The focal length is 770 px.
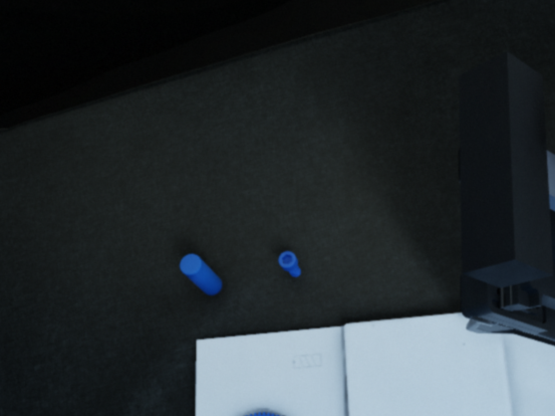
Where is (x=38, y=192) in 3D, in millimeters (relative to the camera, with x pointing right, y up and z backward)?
(-198, 12, -656)

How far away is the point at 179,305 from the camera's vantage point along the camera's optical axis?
584 millimetres

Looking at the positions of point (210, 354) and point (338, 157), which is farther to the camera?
point (338, 157)

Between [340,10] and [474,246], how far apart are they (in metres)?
1.26

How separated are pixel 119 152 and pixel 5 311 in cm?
15.6

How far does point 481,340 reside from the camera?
1.631 ft

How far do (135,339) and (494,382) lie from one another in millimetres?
267

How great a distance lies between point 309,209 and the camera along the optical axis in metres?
0.59

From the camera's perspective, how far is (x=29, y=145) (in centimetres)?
67.3

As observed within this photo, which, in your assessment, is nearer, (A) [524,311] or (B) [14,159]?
(A) [524,311]

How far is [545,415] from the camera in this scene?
1.578 ft

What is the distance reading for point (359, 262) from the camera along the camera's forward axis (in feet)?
1.85

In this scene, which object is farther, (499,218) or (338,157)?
(338,157)

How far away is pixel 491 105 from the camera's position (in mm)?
311

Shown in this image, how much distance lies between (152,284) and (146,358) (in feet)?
0.19

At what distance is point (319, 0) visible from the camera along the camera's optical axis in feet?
4.89

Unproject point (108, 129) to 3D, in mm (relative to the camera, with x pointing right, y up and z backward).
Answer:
(-142, 65, -663)
